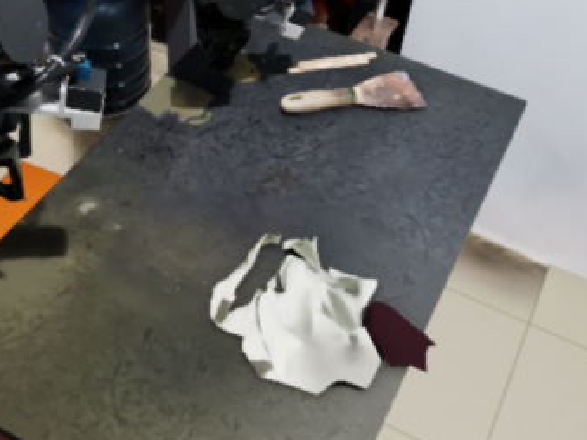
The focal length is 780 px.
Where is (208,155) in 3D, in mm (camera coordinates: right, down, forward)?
(-105, -80, 960)

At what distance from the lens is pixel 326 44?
3.686 ft

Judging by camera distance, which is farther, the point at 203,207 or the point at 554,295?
the point at 554,295

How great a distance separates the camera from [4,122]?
0.640m

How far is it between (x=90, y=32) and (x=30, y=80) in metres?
1.440

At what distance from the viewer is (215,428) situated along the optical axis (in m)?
0.731

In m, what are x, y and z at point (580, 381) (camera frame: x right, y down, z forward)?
(0.643, 0.361, 1.781)

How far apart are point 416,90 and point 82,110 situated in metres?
0.546

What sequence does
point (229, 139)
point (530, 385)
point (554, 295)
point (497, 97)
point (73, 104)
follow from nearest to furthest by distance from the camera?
1. point (73, 104)
2. point (229, 139)
3. point (497, 97)
4. point (530, 385)
5. point (554, 295)

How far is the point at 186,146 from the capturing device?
966 mm

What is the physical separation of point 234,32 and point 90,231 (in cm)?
28.9

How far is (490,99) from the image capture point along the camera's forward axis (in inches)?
42.15

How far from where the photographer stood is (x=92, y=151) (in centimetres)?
94.8

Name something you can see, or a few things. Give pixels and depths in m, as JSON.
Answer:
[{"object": "off-white cloth rag", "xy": [291, 314], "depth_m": 0.797}, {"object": "dark maroon rag", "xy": [402, 347], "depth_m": 0.792}, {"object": "rusty metal scraper", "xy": [395, 87], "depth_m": 1.060}, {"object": "pale wooden stick", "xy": [350, 61], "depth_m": 1.095}]

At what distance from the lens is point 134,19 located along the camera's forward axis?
2002 mm

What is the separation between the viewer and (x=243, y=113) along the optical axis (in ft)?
3.325

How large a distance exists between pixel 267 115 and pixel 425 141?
207mm

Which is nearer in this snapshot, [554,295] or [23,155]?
[23,155]
